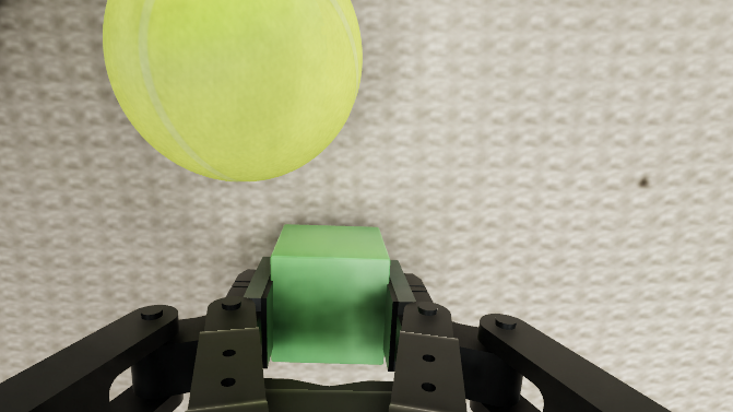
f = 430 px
Tell me how wide the green cube at (342, 294) is. Measure in cm. Answer in JSON.

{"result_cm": 3.5}

How far away from the viewer does the green cube at (342, 294) sit? Measure in cm. Answer in JSON.

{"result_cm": 13.2}

Distance of the yellow tennis ball at (186, 20) from the lens? Measure in cm. Answer in JSON.

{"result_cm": 8.7}

